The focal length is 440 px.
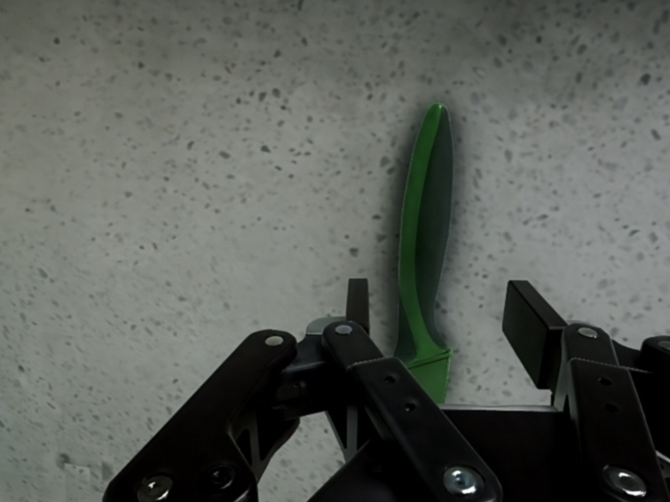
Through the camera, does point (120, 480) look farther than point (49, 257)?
No

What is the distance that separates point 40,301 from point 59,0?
0.150 metres

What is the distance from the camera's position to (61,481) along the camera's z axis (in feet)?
0.886

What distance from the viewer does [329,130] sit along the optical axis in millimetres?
196

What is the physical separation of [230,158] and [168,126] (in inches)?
1.29

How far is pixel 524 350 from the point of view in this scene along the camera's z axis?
0.466 feet

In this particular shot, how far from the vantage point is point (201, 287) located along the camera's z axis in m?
0.224

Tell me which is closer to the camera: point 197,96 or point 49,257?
point 197,96

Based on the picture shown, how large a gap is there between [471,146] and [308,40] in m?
0.084

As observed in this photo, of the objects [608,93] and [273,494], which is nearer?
[608,93]

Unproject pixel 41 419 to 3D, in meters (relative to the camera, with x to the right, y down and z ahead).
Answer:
(-0.170, 0.098, 0.261)

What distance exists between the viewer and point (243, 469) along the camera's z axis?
0.247ft

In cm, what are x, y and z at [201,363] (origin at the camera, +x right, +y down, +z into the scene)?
(-7.0, 5.9, 23.5)

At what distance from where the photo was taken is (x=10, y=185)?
22.8cm

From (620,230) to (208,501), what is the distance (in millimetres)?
191

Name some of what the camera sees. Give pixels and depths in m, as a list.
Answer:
- green knife (419, 239): 0.185 m

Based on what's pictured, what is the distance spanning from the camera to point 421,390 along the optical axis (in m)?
0.088

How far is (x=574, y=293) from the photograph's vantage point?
195 mm
